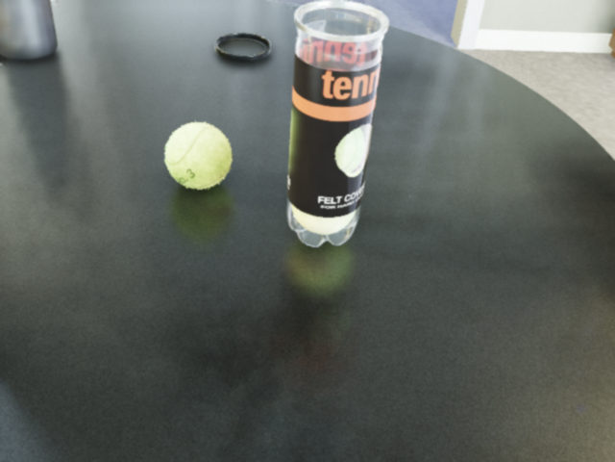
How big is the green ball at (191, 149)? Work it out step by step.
Real span ≈ 6.9 cm
Edge pixels: (174, 131), (221, 179)
Span in the image = sqrt((221 - 174)^2 + (179 - 131)^2) = 67 px
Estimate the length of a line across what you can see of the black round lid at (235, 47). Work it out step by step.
Real span ≈ 8.1 cm
Edge pixels: (215, 47), (270, 47)
Span in the image = 270 - 215 = 55 px
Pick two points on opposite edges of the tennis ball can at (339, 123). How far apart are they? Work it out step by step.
Real span ≈ 6.9 cm
Edge pixels: (291, 122), (371, 125)
Span in the image = sqrt((371 - 291)^2 + (125 - 122)^2) = 80 px
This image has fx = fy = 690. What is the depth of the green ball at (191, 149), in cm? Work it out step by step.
Depth = focal length * real span / span in the image = 690 * 6.9 / 67 = 71.1 cm
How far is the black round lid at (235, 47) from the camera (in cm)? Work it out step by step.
Depth = focal length * real span / span in the image = 690 * 8.1 / 55 = 101.6 cm
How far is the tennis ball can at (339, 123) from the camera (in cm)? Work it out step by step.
Depth = focal length * real span / span in the image = 690 * 6.9 / 80 = 59.5 cm
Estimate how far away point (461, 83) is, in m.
0.962
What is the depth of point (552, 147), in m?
0.838
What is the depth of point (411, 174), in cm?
77.2
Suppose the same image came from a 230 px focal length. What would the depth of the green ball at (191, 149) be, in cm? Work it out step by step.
Depth = focal length * real span / span in the image = 230 * 6.9 / 67 = 23.7 cm
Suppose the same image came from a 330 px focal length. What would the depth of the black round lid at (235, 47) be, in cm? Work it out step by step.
Depth = focal length * real span / span in the image = 330 * 8.1 / 55 = 48.6 cm
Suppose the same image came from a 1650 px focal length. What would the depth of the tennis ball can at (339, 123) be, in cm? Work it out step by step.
Depth = focal length * real span / span in the image = 1650 * 6.9 / 80 = 142.3 cm
